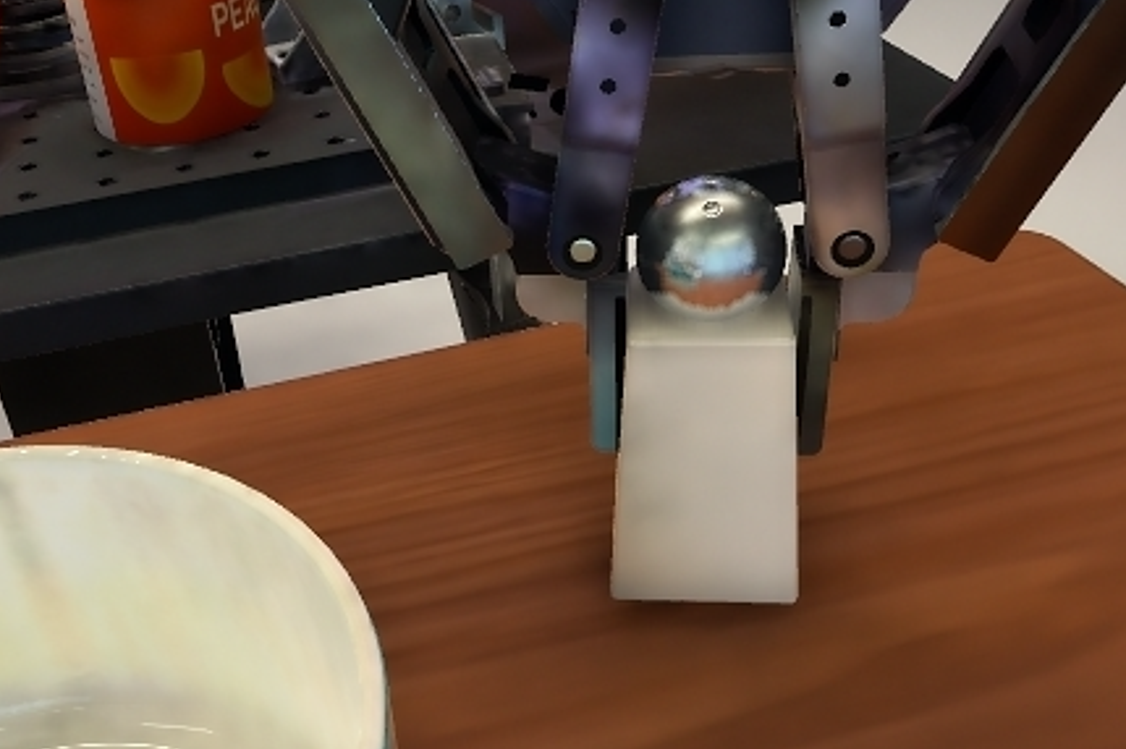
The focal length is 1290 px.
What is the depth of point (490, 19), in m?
0.475
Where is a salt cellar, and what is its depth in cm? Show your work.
Location: (703, 417)
Opposite edges: (623, 388), (795, 388)
Size in pixels = 795 - 623 = 172 px
Physical size ≈ 2.9 cm
Depth = focal length × physical size / size in pixels = 1290 × 2.9 / 172 = 21.8 cm
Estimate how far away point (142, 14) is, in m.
0.413
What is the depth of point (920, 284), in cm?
34.2
